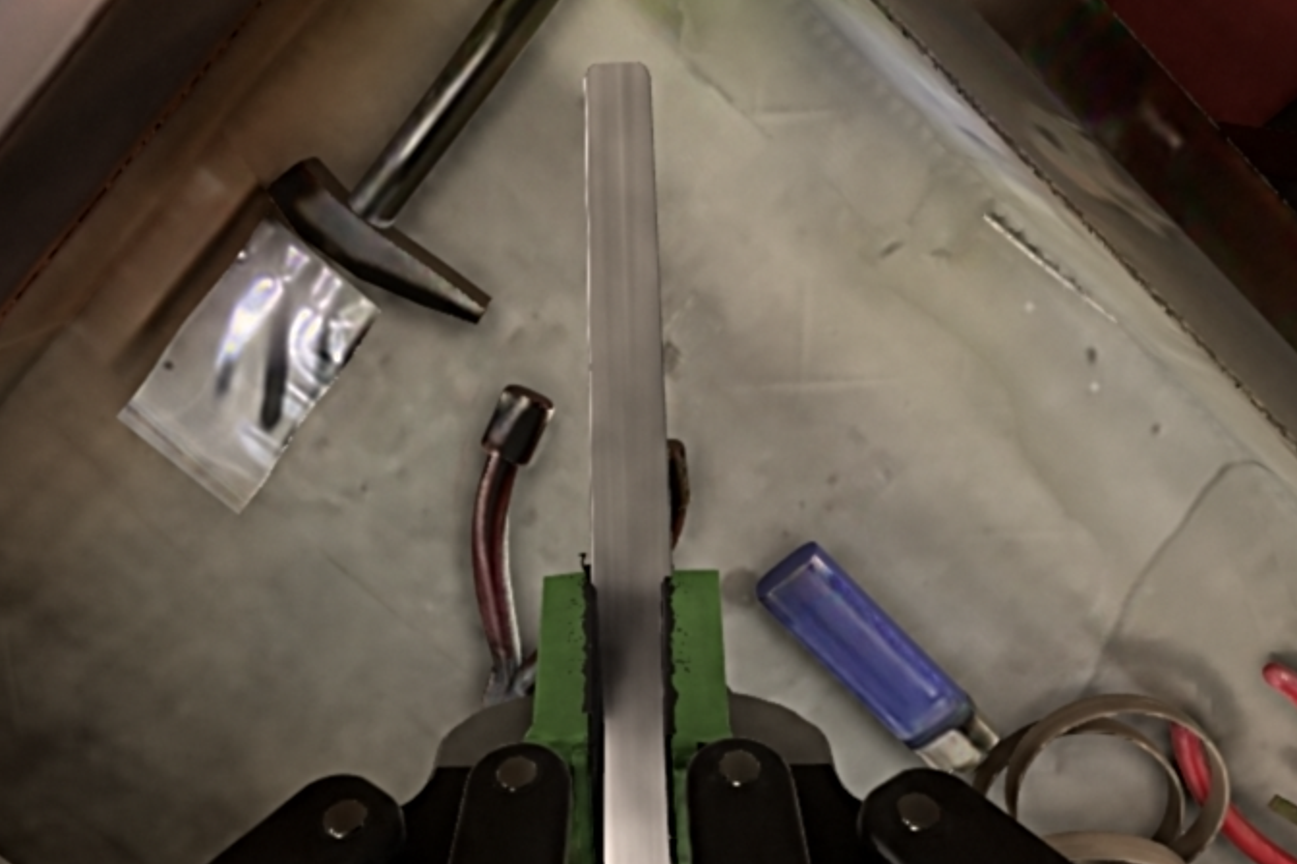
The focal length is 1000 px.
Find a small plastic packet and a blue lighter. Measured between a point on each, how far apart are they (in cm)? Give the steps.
Small plastic packet: at (256, 403), depth ~ 28.2 cm
Blue lighter: at (953, 721), depth ~ 28.9 cm
Offset in the image plane ~ 22.0 cm
Depth offset = 28.9 - 28.2 = 0.7 cm
Distance = sqrt(offset in the image plane**2 + depth offset**2) = sqrt(22.0**2 + 0.7**2) = 22.0 cm
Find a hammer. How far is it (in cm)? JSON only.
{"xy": [424, 144], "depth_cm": 25.1}
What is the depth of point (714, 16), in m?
0.254
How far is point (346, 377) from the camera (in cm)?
28.2
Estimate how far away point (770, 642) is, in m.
0.298
